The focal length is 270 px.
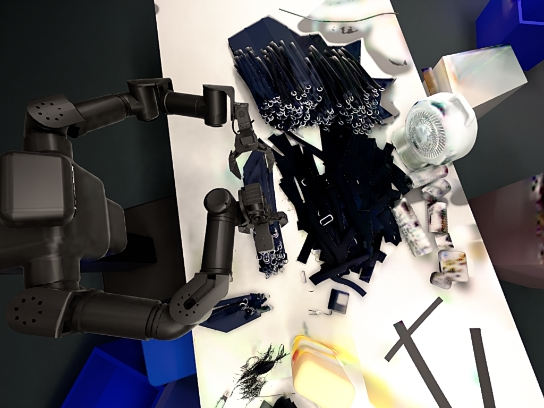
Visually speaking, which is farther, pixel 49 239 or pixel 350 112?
pixel 350 112

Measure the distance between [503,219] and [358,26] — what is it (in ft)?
4.010

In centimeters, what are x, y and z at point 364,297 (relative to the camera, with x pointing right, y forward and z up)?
(34.8, 100.0, -35.0)

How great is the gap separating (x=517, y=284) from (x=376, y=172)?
142.9 cm

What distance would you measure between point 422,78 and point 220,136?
1.767 m

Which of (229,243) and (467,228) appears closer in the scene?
(229,243)

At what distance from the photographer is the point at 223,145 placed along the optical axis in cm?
116.4

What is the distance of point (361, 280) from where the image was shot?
3.328ft

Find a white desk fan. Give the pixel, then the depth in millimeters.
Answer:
(447, 138), 912 millimeters

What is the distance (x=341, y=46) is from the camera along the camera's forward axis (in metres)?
1.236

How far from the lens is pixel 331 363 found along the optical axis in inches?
30.29

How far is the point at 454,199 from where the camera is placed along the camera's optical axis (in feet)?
3.527

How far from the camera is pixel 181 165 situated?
3.771ft

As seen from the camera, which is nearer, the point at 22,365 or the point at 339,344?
the point at 339,344

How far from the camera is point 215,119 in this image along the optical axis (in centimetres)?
87.0

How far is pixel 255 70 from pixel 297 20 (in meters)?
0.408

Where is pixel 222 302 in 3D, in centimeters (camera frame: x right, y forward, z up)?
(-18.4, 98.9, -36.4)

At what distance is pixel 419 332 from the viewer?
3.170ft
